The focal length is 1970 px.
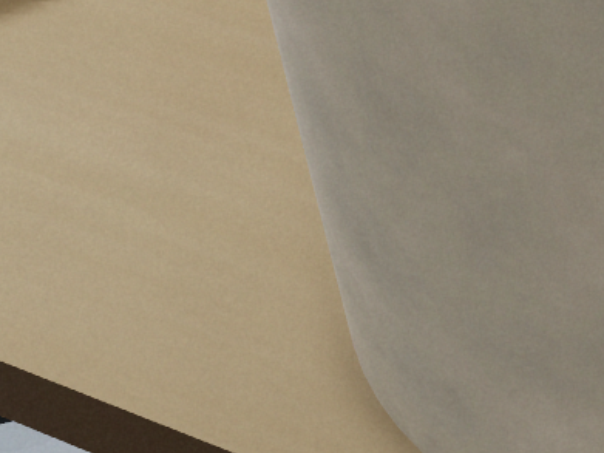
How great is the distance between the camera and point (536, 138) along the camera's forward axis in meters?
0.323

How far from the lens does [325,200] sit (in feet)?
1.315

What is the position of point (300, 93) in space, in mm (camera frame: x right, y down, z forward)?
(0, -26, 379)

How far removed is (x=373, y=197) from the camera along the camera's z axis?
369 mm

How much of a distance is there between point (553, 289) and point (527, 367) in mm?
26

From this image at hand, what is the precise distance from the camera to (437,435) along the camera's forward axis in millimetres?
413

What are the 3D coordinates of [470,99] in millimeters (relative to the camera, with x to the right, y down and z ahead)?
(28, -21, 325)

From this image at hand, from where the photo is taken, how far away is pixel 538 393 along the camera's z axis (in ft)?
1.231

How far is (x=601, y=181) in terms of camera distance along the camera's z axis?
0.325 m

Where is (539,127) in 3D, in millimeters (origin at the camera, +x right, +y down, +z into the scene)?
(39, -16, 321)

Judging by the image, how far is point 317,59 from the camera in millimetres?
355

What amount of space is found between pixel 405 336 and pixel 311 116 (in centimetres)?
5.1

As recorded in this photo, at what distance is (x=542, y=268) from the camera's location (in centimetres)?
34.7

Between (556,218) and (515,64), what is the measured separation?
3.5 cm

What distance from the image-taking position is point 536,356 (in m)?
0.367
